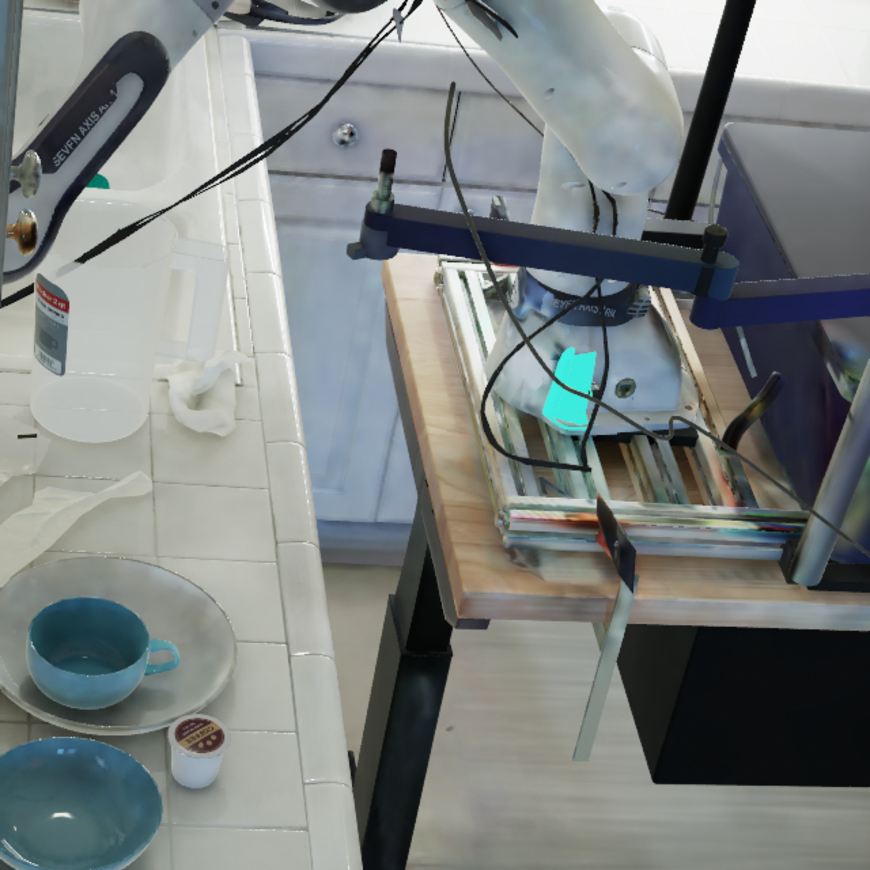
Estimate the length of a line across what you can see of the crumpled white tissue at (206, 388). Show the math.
Actual span ≈ 7.9 cm
Edge pixels: (159, 378), (235, 395)
Span in the image = sqrt((235 - 159)^2 + (395 - 378)^2) = 78 px
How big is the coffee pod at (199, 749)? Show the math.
Actual span ≈ 6.0 cm
Edge pixels: (199, 714), (199, 788)
Span in the image = 788 - 714 = 74 px
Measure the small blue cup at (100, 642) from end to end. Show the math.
Actual span ≈ 10.6 cm
Edge pixels: (35, 682), (141, 618)
Span in the image = sqrt((141 - 35)^2 + (682 - 618)^2) = 124 px
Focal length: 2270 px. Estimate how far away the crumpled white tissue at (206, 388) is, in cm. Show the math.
Distance = focal length * actual span / span in the image = 2270 * 7.9 / 78 = 229.9 cm
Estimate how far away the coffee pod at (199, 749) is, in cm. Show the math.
Distance = focal length * actual span / span in the image = 2270 * 6.0 / 74 = 184.1 cm
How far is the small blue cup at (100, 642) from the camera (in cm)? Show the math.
Distance = focal length * actual span / span in the image = 2270 * 10.6 / 124 = 194.0 cm
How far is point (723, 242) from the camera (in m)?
1.58
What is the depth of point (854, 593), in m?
2.23
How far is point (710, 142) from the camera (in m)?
2.63
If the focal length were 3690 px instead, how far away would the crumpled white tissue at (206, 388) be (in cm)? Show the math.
Distance = focal length * actual span / span in the image = 3690 * 7.9 / 78 = 373.7 cm
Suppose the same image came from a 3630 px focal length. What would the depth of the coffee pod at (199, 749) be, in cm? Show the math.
Distance = focal length * actual span / span in the image = 3630 * 6.0 / 74 = 294.3 cm
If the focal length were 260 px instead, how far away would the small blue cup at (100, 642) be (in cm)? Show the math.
Distance = focal length * actual span / span in the image = 260 * 10.6 / 124 = 22.2 cm
